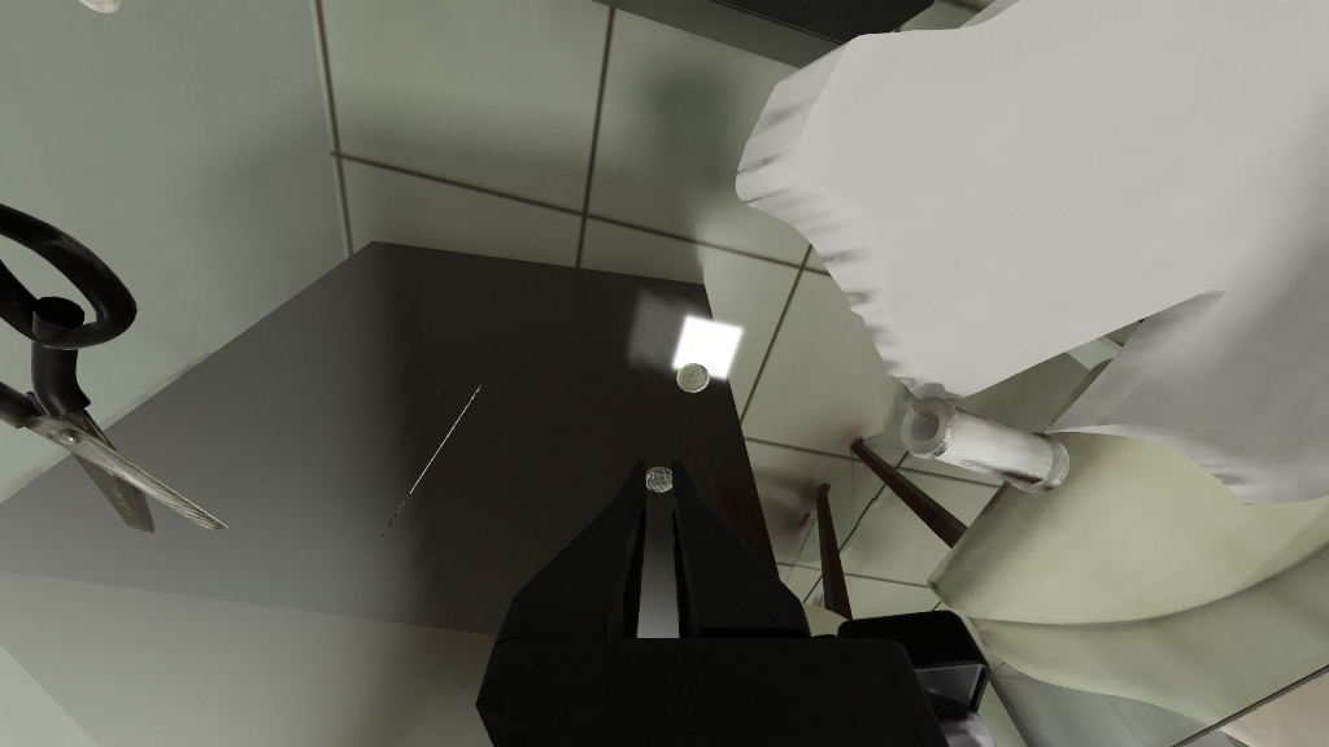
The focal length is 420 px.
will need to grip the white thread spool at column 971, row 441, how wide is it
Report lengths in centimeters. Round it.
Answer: 2 centimeters
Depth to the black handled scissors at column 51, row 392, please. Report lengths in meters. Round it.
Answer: 0.14 meters
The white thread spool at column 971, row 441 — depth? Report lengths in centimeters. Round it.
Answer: 14 centimeters
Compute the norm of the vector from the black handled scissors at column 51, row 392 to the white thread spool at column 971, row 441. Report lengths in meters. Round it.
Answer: 0.30 meters
